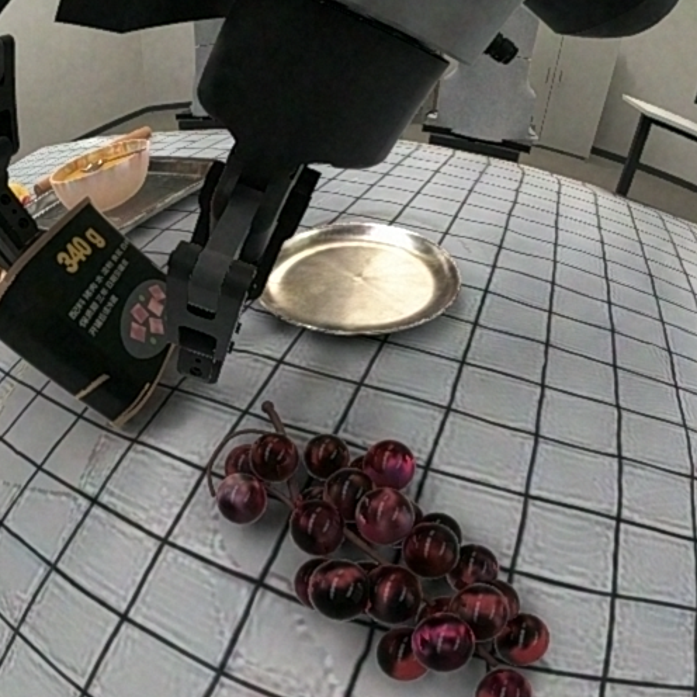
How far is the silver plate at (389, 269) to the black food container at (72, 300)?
209 mm
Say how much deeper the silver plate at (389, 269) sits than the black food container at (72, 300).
142 mm
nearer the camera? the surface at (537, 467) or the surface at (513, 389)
The surface at (537, 467)
